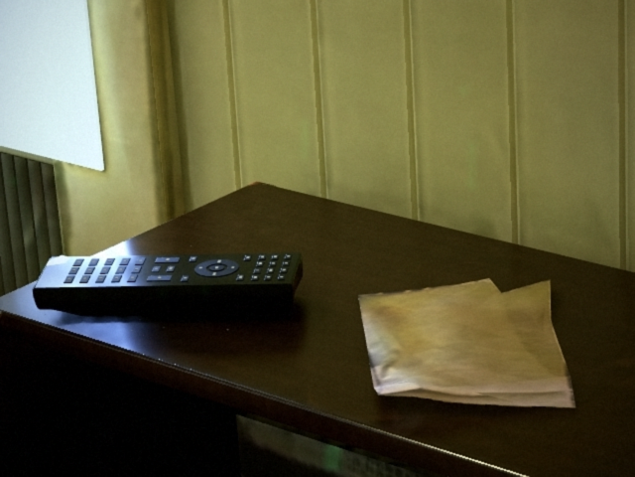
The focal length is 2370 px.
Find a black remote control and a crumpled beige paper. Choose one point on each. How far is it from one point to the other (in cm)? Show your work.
Black remote control: pixel (70, 283), depth ≈ 143.6 cm
Crumpled beige paper: pixel (478, 365), depth ≈ 133.5 cm
Difference across the image ≈ 24.4 cm
Depth difference = 143.6 − 133.5 = 10.1 cm
Distance = √(difference across the image² + depth difference²) = √(24.4² + 10.1²) = 26.4 cm
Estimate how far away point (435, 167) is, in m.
1.596
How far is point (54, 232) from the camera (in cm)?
192.0
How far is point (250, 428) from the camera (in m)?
1.471
